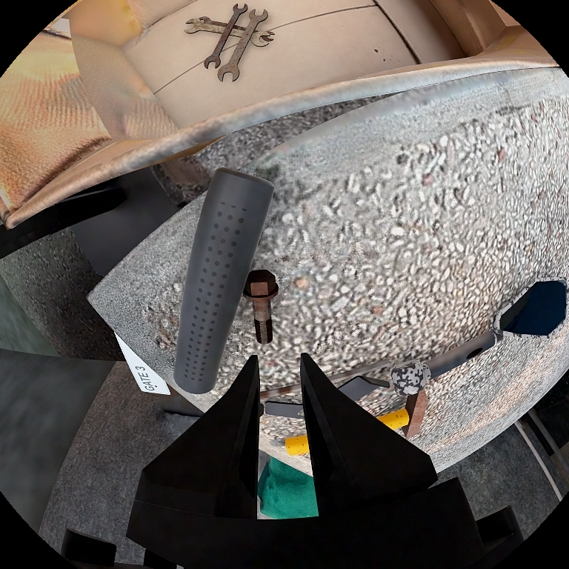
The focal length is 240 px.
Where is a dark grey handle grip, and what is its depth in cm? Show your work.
Location: (207, 301)
Endpoints: (186, 273), (242, 290)
Size in the image = √((242 - 186)² + (290 - 273)²) = 59 px
True size ≈ 2.7 cm
Depth = focal length · true size / size in the image = 240 · 2.7 / 59 = 11.0 cm
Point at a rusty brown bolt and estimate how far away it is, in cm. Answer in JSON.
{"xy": [265, 280], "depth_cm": 11.6}
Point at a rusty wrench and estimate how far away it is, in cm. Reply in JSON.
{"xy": [253, 26], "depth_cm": 19.4}
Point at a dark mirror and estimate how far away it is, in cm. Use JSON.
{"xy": [534, 312], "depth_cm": 13.7}
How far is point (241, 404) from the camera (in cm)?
6.6
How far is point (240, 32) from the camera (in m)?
0.20
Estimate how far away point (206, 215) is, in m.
0.09
